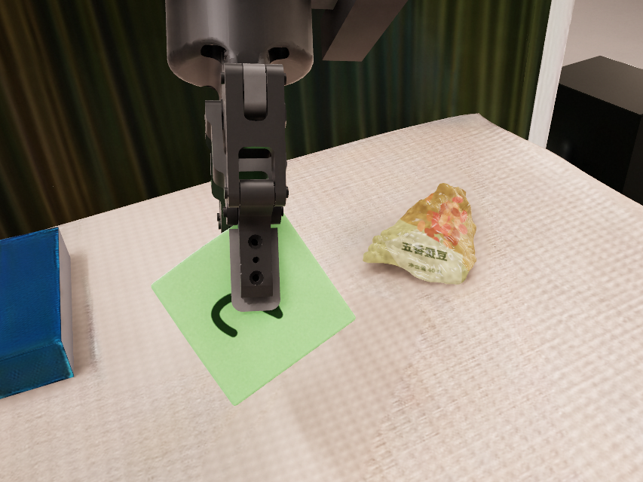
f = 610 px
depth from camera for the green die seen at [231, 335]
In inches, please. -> 10.7
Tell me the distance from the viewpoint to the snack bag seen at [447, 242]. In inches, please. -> 20.1
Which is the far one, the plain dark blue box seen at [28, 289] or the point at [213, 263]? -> plain dark blue box seen at [28, 289]
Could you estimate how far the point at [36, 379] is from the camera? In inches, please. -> 17.2
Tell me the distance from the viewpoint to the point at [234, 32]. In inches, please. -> 11.0
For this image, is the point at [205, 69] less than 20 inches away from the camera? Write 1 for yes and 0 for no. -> 1
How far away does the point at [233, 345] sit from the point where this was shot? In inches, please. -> 10.7
